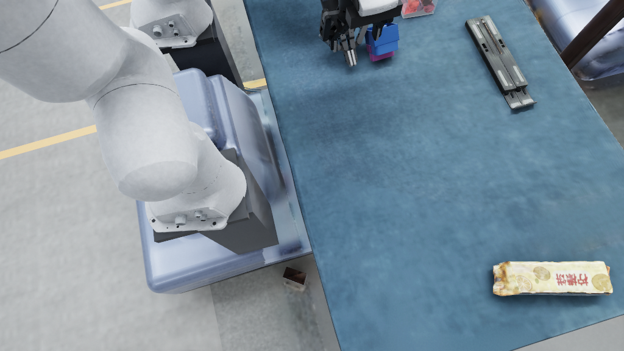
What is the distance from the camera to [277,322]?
1.414 metres

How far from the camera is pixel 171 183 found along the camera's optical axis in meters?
0.424

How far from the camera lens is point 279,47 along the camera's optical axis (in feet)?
3.054

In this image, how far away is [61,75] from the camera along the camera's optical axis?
31.7 cm

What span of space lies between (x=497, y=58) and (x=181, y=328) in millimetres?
1437

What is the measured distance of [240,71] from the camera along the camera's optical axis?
1.839 metres

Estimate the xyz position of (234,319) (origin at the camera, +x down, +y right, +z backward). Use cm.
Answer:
(57.9, -31.2, -142.4)

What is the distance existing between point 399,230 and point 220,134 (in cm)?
47.2

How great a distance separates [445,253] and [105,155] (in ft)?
2.072

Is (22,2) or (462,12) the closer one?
(22,2)

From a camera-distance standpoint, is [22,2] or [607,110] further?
[607,110]

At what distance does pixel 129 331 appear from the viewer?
1.427 metres

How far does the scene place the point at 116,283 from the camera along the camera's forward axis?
4.904 ft

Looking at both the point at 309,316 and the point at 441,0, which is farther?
the point at 309,316

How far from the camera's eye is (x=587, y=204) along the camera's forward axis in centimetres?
75.2

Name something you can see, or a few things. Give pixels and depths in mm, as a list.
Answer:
- yellow biscuit package (590, 280): 651 mm
- folding laptop stand (510, 70): 855 mm

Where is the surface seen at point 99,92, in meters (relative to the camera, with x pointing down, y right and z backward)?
(-0.100, -0.258, -0.430)

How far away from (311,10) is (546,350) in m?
1.468
